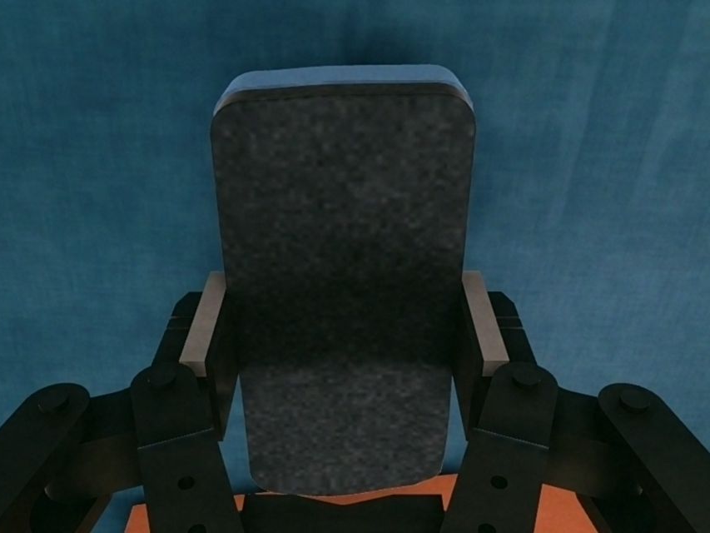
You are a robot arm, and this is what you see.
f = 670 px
Farther one, the dark eraser at 364,273 or the point at 650,78?
A. the point at 650,78
B. the dark eraser at 364,273
Answer: A
Now find how far the point at 650,78 is from the dark eraser at 364,273.
A. 5.7 cm
B. 10.0 cm
C. 17.7 cm
D. 3.2 cm
Answer: B
Next, the distance between the point at 449,283 and the point at 336,92.
A. 3.4 cm
B. 5.0 cm
Answer: B
Is the gap between the camera and the point at 128,281 smaller than 52 cm?
A. No
B. Yes
Answer: B
How far is the point at 336,92 from me, looking through this camera?
A. 19.9 cm
B. 46.3 cm
C. 30.3 cm
D. 13.0 cm
Answer: D
Does the point at 380,146 sit beyond the 6 cm mark from the camera?
A. Yes
B. No
Answer: A
How far is the point at 449,283 from me, looking through this camera?
A. 28.4 cm
B. 15.1 cm
C. 8.0 cm
Answer: B
